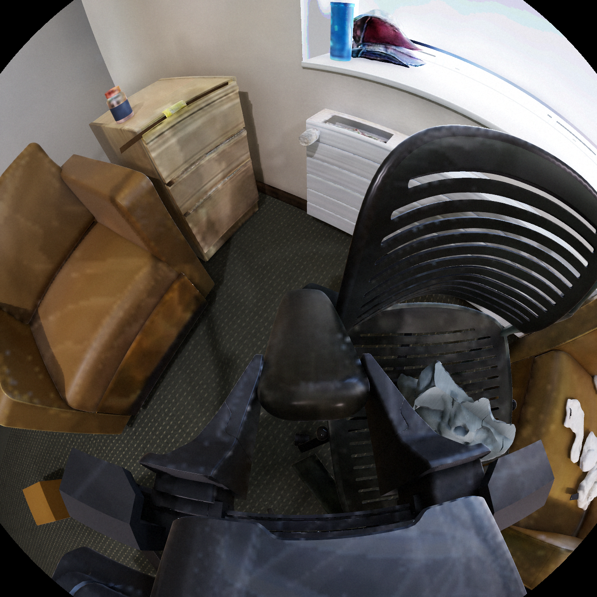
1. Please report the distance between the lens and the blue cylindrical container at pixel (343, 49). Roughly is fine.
21 in
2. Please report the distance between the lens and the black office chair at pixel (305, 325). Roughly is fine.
6 in
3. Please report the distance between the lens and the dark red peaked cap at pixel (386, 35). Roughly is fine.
18 in
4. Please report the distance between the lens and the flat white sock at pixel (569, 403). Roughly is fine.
16 in
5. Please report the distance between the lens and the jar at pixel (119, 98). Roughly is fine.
19 in
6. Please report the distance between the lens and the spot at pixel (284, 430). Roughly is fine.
34 in
